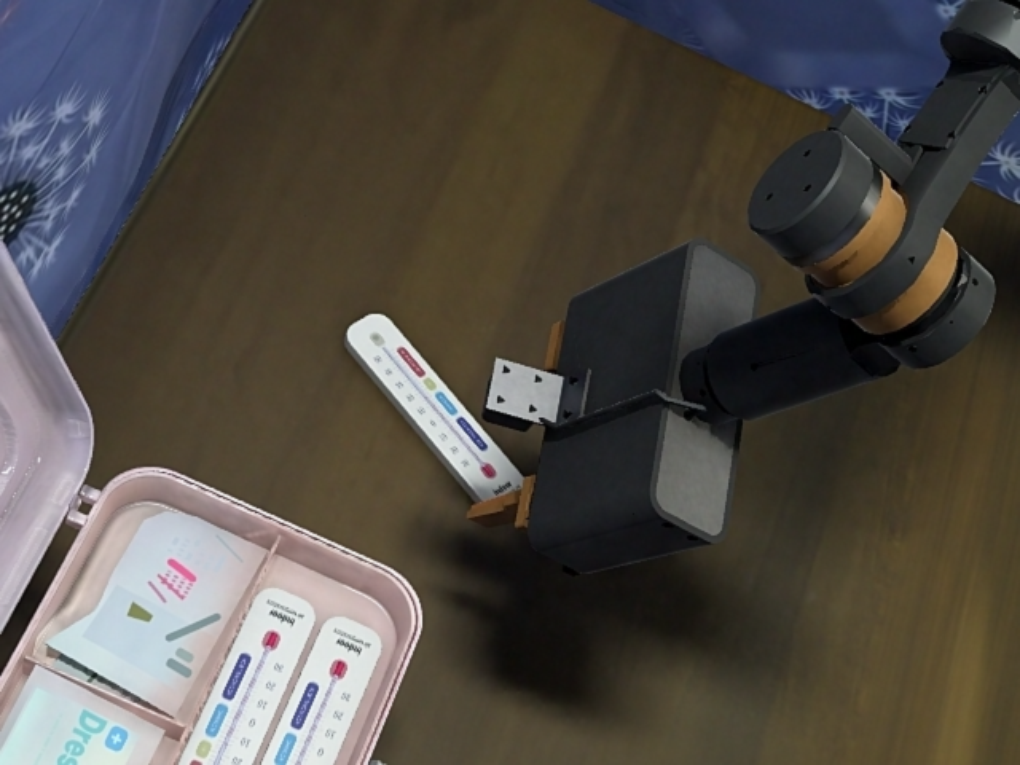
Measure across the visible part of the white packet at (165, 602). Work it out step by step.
Real size ≈ 5.7 cm
Endpoints: (113, 572), (220, 634)
Size in the image = √((220 − 113)² + (634 − 572)²) = 124 px
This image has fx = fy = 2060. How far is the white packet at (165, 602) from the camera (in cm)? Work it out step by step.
Distance from the camera = focal length × real size ÷ size in the image = 2060 × 5.7 ÷ 124 = 94.7 cm
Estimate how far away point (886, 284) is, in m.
0.80
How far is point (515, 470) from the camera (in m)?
1.17
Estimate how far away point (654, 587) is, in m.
1.16
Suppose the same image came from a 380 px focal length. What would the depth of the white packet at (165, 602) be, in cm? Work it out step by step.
Distance from the camera = focal length × real size ÷ size in the image = 380 × 5.7 ÷ 124 = 17.5 cm
